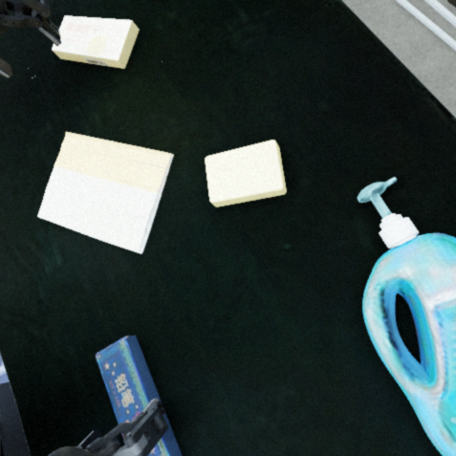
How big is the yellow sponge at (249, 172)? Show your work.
Physical size: about 10.0 cm
Opposite edges: (207, 180), (282, 166)
Size in pixels = sqrt((282 - 207)^2 + (180 - 166)^2) = 76 px
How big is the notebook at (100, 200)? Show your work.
Physical size: about 15.3 cm
Opposite edges: (89, 236), (119, 142)
Size in pixels = sqrt((119 - 89)^2 + (236 - 142)^2) = 99 px
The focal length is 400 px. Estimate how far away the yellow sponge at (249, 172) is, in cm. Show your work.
Depth = focal length * physical size / size in pixels = 400 * 10.0 / 76 = 52.6 cm
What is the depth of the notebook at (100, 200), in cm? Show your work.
Depth = focal length * physical size / size in pixels = 400 * 15.3 / 99 = 61.8 cm
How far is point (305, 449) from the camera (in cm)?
45.0
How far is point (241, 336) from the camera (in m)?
0.50
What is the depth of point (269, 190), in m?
0.50
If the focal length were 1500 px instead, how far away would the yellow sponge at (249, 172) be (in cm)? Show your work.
Depth = focal length * physical size / size in pixels = 1500 * 10.0 / 76 = 197.4 cm
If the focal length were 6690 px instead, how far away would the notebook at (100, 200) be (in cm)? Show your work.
Depth = focal length * physical size / size in pixels = 6690 * 15.3 / 99 = 1033.9 cm
